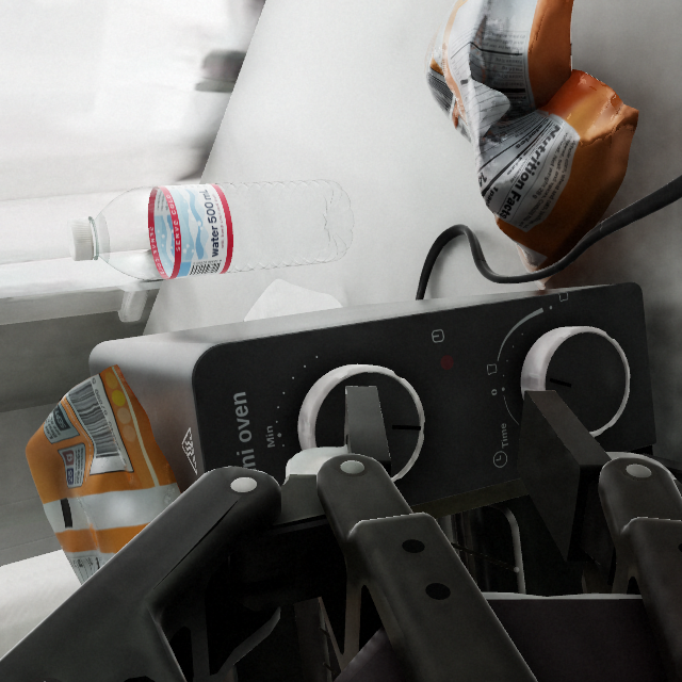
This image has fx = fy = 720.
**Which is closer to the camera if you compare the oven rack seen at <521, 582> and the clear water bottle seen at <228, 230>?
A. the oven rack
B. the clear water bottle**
A

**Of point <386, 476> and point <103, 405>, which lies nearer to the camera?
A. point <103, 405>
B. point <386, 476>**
B

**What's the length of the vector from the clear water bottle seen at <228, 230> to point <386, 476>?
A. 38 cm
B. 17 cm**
A

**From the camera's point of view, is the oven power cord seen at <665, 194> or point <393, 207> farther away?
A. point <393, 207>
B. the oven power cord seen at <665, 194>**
A

